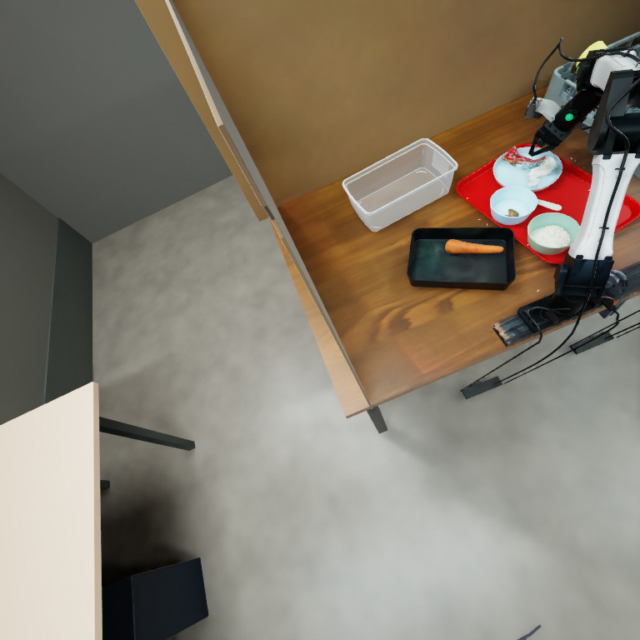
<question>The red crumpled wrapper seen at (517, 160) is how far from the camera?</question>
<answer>approximately 1044 millimeters</answer>
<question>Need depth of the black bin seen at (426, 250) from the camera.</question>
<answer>approximately 1007 millimeters</answer>
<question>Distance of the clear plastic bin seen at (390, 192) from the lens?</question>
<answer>approximately 1144 millimeters</answer>
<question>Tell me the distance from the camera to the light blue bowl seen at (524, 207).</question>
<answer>approximately 986 millimeters</answer>
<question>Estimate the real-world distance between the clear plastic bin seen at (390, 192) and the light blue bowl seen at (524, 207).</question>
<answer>approximately 405 millimeters</answer>
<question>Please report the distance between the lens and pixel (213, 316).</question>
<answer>approximately 2080 millimeters</answer>
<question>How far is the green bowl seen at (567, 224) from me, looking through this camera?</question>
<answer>approximately 900 millimeters</answer>
